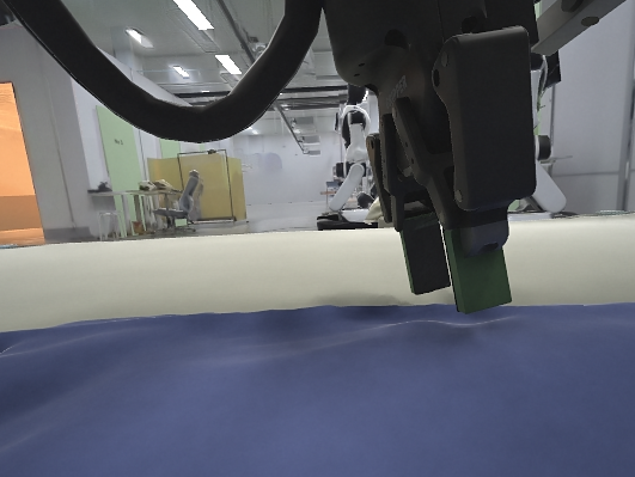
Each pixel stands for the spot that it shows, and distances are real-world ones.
How much is the distance from the point at x=494, y=85 to the point at x=291, y=452? Tell me briefly.
Approximately 0.131 m.
Along the viewing direction, how far away is the point at x=494, y=85? Tell me briefly.
Roughly 0.138 m from the viewpoint.
Please report the distance between the lens and the point at x=196, y=120. Tell me briefly.
0.241 m from the camera.
Determine whether the point at x=512, y=59 is positioned at a distance of less than 0.2 m from the camera.
yes
How far does the camera sit from the point at x=500, y=356? Tell me briefly.
Depth: 0.131 m.
Need depth of the point at x=333, y=428 from the camera. Tell me briefly.
0.096 m from the camera.
What's the camera depth reading for the point at x=322, y=320? Tell me briefly.
The point at x=322, y=320 sits about 0.212 m away.
What's the depth to the point at x=291, y=452? Tell me briefly.
That's 0.088 m.
